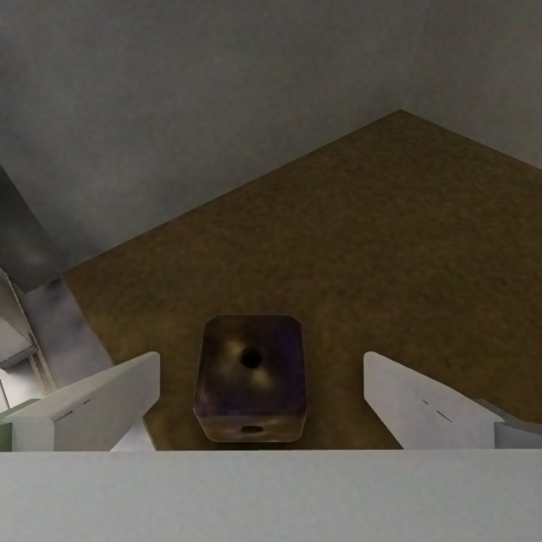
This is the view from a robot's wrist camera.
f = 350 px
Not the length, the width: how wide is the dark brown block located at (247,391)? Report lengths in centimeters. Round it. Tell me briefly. To fit around the dark brown block located at (247,391), the fingers should spread 4 cm.
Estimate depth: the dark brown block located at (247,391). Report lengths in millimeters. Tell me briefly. The dark brown block located at (247,391) is at a depth of 110 mm.
